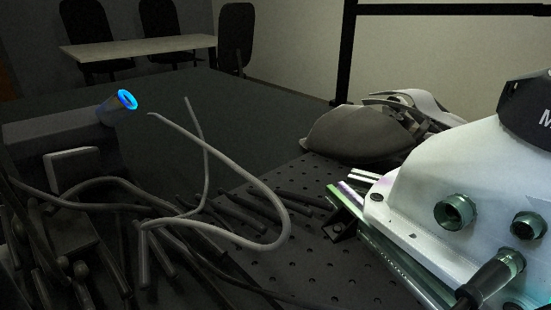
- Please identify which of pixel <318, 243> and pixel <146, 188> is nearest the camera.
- pixel <318, 243>
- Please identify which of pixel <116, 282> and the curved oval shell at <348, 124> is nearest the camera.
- pixel <116, 282>
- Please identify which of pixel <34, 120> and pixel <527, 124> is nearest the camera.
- pixel <527, 124>
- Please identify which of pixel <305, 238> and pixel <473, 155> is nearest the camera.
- pixel <473, 155>
